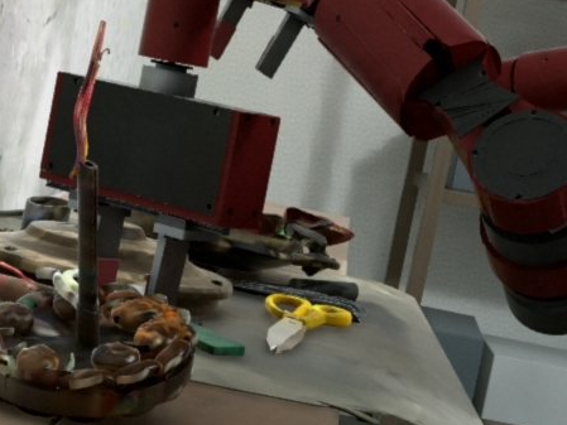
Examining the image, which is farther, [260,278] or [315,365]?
[260,278]

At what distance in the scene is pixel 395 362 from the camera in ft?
5.069

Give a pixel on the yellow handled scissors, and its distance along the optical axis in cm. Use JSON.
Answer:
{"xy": [304, 320], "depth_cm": 157.1}

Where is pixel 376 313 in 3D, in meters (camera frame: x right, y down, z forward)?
(0.089, 0.096, 1.793)

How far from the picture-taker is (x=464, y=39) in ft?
3.530

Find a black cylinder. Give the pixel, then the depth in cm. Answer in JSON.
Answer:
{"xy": [341, 286], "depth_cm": 179.7}

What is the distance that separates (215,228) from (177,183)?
39mm

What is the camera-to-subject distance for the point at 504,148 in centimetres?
104.4

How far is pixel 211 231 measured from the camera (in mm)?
1176

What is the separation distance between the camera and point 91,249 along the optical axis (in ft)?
3.589

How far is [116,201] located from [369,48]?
0.222 meters

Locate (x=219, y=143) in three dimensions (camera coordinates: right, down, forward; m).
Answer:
(-0.040, -0.043, 1.166)

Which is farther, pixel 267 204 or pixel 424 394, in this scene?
pixel 267 204

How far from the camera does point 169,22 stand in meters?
1.195

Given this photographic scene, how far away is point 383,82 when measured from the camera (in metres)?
1.089

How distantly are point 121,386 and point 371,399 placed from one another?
1.027 ft

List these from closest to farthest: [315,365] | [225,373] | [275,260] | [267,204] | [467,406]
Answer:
[225,373] → [315,365] → [467,406] → [275,260] → [267,204]

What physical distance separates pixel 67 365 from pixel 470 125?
0.271 m

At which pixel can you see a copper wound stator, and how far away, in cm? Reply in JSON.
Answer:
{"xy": [94, 366], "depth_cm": 108.0}

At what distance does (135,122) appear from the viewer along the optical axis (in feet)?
3.963
